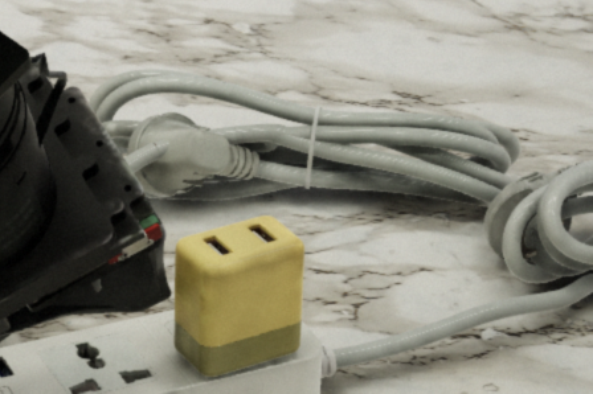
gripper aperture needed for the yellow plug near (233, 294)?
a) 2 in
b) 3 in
a)
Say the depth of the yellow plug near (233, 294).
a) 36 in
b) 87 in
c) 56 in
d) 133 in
a)
